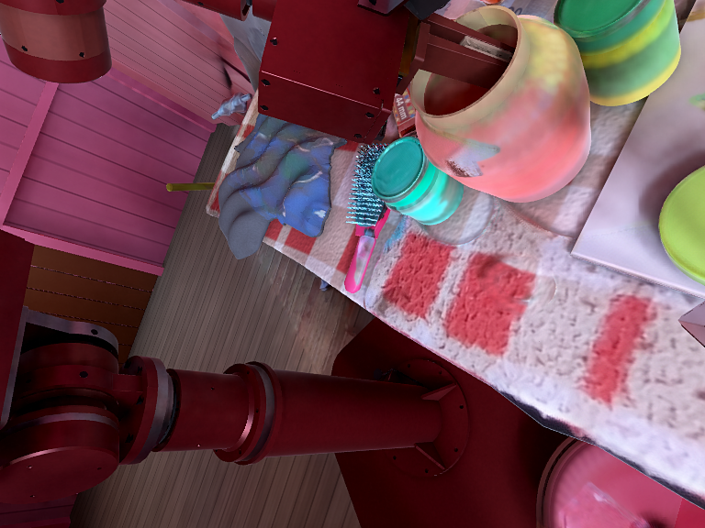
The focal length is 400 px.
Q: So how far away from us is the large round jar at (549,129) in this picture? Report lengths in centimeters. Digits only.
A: 24.9
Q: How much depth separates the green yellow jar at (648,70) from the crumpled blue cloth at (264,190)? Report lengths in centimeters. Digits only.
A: 31.5
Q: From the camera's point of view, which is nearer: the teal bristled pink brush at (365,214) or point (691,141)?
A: point (691,141)
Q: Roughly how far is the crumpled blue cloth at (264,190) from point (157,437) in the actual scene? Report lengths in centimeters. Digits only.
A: 34.8
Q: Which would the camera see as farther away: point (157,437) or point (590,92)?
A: point (157,437)
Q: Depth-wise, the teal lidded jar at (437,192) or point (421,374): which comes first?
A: teal lidded jar at (437,192)
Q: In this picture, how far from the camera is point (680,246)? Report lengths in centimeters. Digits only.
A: 24.6
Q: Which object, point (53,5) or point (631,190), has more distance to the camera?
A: point (631,190)
